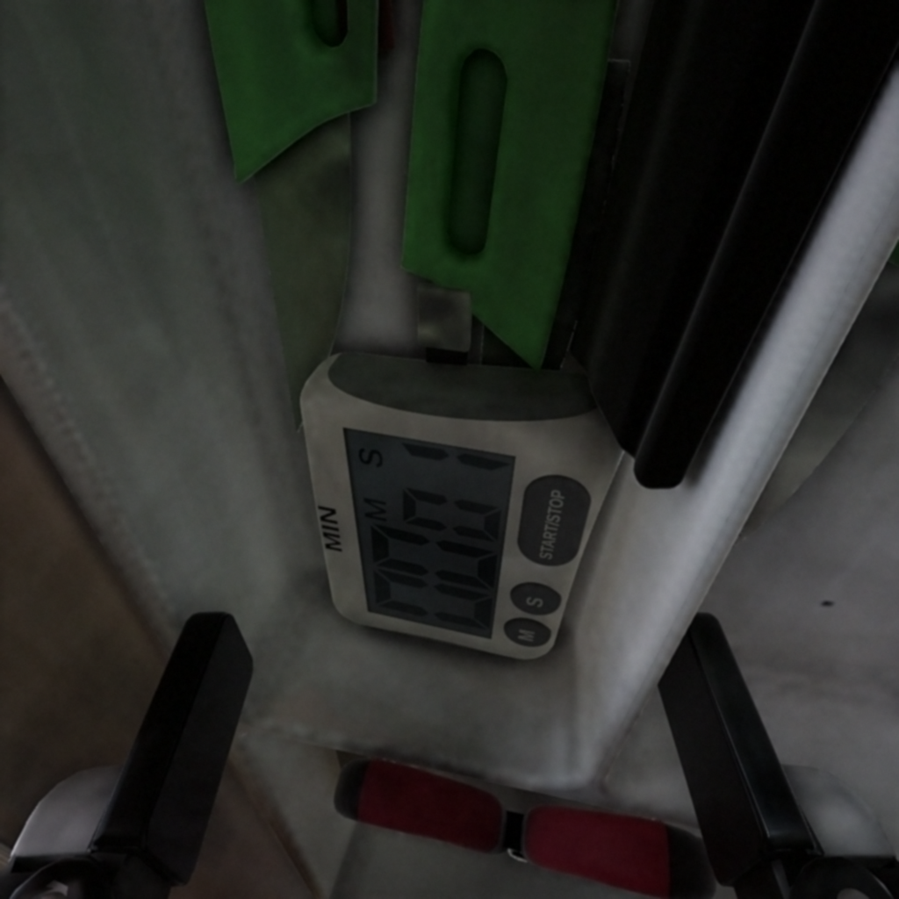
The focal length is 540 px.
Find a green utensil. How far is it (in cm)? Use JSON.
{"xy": [492, 167], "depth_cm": 8.1}
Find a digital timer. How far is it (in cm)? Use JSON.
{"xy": [449, 557], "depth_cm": 12.3}
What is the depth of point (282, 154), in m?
0.087
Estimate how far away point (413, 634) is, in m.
0.149
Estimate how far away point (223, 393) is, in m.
0.111
